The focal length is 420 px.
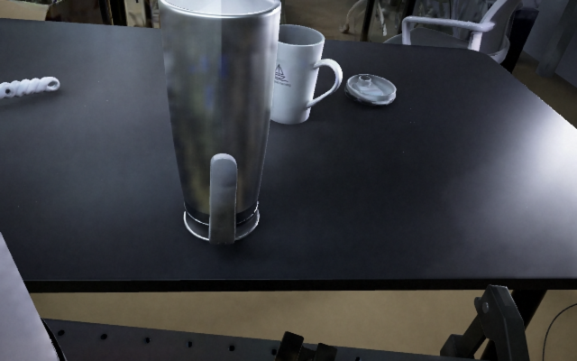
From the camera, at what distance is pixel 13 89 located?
1.943ft

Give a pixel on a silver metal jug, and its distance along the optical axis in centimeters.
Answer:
(206, 80), 31.8 centimeters

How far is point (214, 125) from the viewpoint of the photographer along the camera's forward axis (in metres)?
0.34

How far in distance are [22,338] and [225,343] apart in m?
0.26

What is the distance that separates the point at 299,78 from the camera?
59.2 cm

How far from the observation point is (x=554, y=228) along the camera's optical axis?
502mm

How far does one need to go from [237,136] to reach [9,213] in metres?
0.27

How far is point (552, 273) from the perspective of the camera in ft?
1.46

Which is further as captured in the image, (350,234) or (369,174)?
(369,174)

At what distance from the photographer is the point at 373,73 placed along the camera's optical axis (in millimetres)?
828

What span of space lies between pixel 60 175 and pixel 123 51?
0.39m

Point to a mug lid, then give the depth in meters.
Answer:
(377,85), 0.772 meters

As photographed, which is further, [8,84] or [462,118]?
[462,118]

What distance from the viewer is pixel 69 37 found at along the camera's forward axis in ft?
2.73

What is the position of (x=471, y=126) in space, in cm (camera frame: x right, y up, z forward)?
(30.2, 8.8, 68.9)

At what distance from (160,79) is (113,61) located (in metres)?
0.12

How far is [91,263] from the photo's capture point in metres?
0.40

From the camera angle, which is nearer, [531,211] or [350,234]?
[350,234]

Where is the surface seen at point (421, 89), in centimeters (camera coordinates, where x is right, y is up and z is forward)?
(25.0, 17.0, 78.8)
